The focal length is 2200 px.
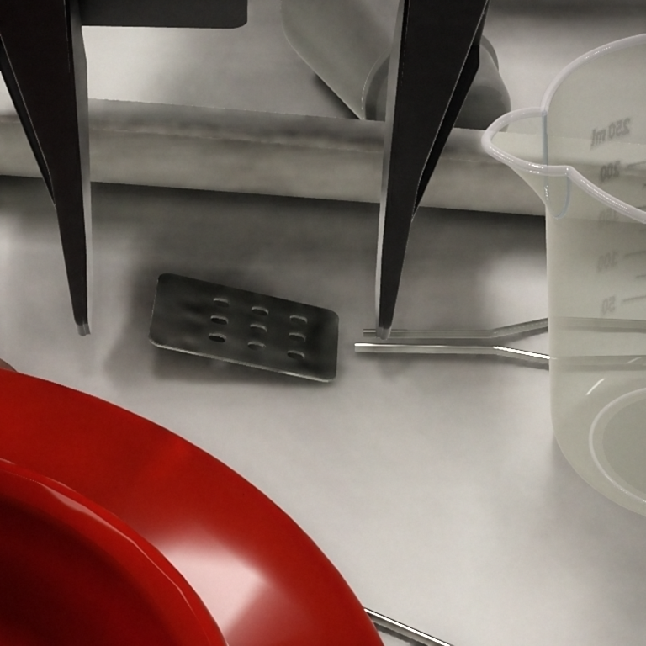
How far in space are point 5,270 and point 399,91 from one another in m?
0.122

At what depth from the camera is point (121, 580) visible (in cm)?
38.3

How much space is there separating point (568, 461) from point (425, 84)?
3.57 inches

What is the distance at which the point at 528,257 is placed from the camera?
0.561 m

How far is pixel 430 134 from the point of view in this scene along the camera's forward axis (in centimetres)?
48.8

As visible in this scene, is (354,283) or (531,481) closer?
(531,481)

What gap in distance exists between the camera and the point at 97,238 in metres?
0.562

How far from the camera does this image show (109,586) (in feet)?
1.263

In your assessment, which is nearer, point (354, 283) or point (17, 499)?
point (17, 499)

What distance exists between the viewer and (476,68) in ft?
1.759

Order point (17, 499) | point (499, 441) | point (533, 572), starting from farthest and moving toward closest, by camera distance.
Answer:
point (499, 441)
point (533, 572)
point (17, 499)

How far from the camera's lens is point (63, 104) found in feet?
1.584

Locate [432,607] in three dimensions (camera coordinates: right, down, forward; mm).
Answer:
(23, 59, 457)

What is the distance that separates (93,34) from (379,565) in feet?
0.759

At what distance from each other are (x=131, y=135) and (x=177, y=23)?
37 mm

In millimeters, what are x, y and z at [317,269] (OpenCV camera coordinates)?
(-1, -13, 554)

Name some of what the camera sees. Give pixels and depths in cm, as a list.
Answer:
- slotted metal spatula [193, 310]: 52.3 cm

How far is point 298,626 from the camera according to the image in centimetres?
41.8
